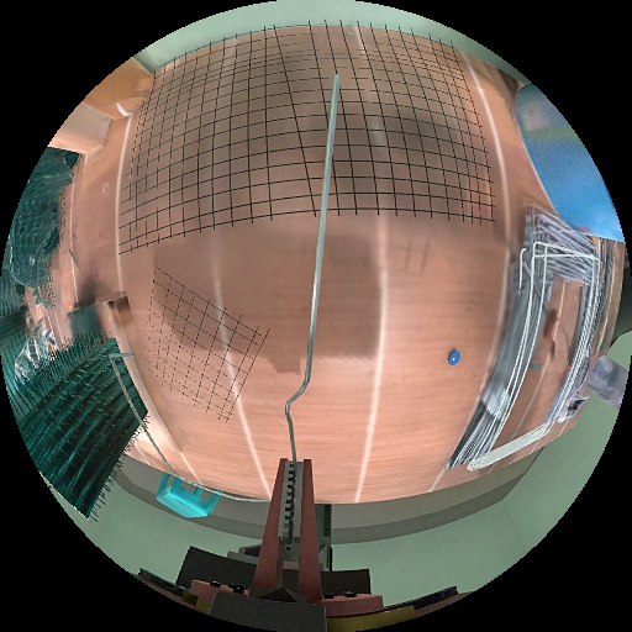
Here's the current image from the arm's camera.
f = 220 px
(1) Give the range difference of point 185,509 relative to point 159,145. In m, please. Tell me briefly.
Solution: Around 0.754 m deeper.
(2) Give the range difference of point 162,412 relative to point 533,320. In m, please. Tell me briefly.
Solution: Around 0.043 m deeper.
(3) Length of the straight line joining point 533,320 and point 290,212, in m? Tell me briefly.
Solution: Close to 0.225 m.
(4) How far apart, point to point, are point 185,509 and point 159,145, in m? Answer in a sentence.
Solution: It's about 1.769 m.
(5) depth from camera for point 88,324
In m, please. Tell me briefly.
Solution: Approximately 0.143 m.
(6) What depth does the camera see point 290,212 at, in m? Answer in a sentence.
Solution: It's 0.124 m away.
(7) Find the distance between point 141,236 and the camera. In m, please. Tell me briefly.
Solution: Looks like 0.130 m.
